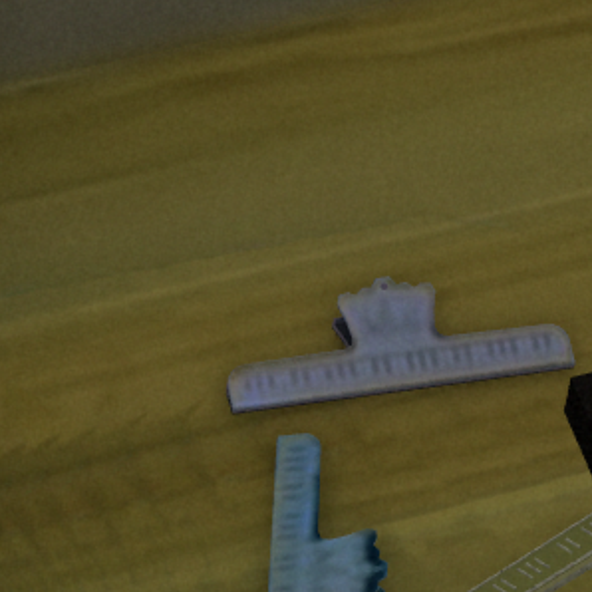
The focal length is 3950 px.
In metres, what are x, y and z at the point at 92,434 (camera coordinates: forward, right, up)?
(1.580, -0.082, -0.055)

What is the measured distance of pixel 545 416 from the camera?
1609mm

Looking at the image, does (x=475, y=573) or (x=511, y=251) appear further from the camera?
(x=511, y=251)

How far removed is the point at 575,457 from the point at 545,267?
101mm

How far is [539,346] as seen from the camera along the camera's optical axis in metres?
1.62

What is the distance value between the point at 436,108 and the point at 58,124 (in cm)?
16.5

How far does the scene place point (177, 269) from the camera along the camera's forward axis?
1640 mm

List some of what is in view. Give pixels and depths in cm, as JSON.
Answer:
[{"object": "blue bag clip", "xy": [324, 585], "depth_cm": 152.8}, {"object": "clear yellow bag clip", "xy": [573, 547], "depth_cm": 155.7}, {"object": "lilac bag clip", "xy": [380, 320], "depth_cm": 161.5}]

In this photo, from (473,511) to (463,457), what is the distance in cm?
2.7

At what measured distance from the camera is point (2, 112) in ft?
5.54

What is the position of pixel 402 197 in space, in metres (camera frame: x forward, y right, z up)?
(1.679, 0.045, 0.042)

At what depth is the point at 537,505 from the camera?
1.58 metres

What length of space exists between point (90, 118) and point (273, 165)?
81 mm

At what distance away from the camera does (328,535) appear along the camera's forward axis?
1559 millimetres

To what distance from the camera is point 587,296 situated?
165.3 centimetres

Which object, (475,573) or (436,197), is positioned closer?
(475,573)

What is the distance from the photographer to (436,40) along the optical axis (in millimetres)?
1741
